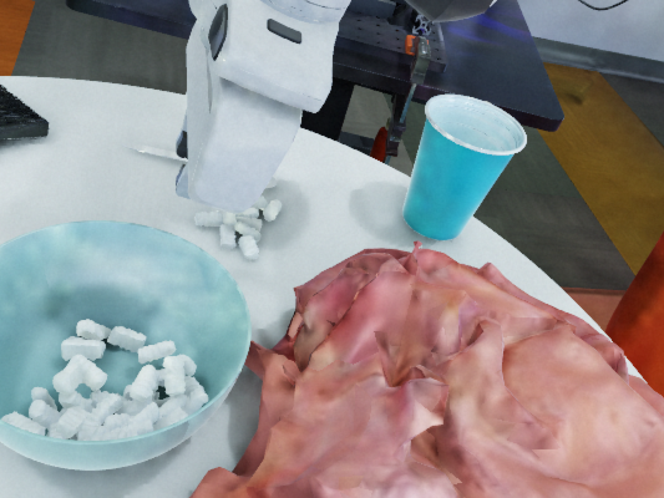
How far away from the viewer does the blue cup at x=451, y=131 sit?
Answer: around 64.1 cm
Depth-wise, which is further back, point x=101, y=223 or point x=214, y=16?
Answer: point x=101, y=223
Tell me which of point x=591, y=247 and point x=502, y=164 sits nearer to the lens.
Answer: point x=502, y=164
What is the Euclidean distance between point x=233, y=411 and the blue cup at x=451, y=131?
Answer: around 34.4 cm
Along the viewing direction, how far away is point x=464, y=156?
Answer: around 56.7 cm
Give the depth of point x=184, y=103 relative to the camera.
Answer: around 70.9 cm
